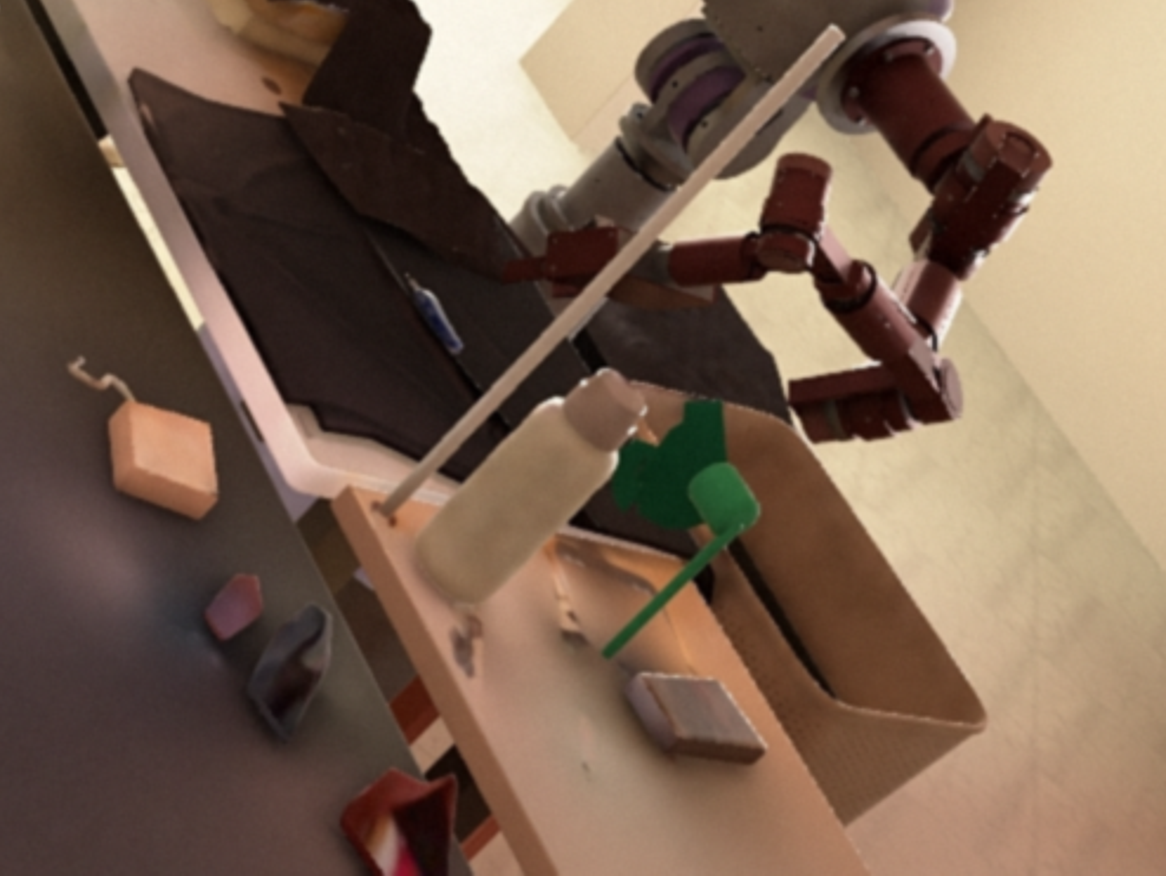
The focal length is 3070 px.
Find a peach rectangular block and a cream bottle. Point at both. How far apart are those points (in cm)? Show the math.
Peach rectangular block: at (166, 459), depth ≈ 256.9 cm
Cream bottle: at (555, 485), depth ≈ 266.7 cm
Offset across the image ≈ 33.1 cm
Depth offset = 266.7 − 256.9 = 9.8 cm
Straight-line distance = √(offset across the image² + depth offset²) = √(33.1² + 9.8²) = 34.5 cm
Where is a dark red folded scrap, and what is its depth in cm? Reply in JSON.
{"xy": [402, 829], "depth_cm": 241.1}
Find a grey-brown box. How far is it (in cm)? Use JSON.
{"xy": [704, 718], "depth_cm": 282.6}
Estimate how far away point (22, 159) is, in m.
2.86
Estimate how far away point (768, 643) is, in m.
3.12
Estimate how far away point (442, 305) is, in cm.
315.1
